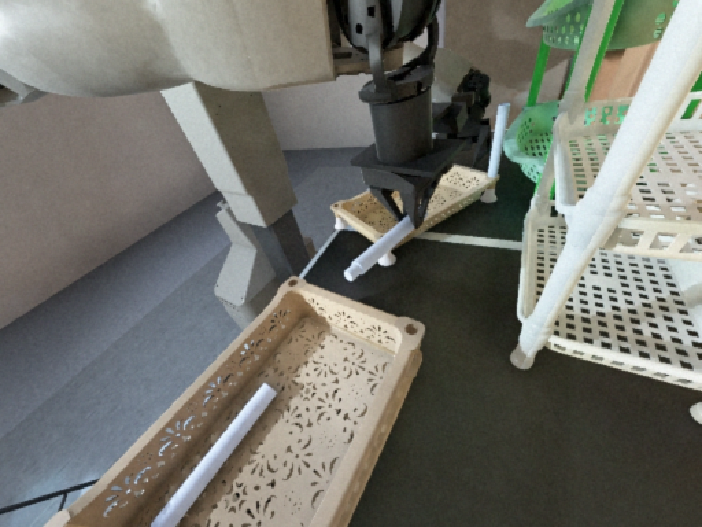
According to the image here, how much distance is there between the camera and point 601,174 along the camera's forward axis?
158 millimetres

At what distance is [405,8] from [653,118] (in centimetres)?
15.6

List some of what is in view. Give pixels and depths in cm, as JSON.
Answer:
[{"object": "stacked beige baskets", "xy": [396, 372], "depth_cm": 24.3}, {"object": "white pole", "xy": [364, 262], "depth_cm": 27.7}]

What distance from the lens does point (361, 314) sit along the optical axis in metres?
0.299

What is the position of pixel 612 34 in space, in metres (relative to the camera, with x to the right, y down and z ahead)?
(0.342, -0.299, 0.335)

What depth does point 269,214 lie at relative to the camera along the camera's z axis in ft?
2.688

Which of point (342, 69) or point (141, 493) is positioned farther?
point (141, 493)

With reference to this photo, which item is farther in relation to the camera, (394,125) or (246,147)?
(246,147)

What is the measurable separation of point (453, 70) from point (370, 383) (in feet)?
2.404

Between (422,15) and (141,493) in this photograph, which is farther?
(141,493)

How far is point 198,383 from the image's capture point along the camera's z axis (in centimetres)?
27.4

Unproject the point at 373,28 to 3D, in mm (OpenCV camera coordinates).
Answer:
(16, -163, 177)

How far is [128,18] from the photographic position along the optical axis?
0.586 feet

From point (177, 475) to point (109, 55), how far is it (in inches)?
14.69

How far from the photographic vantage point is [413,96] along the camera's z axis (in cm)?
21.6

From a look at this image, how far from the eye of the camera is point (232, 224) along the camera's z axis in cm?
102.8

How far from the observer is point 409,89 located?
0.207m

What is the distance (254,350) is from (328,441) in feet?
0.444
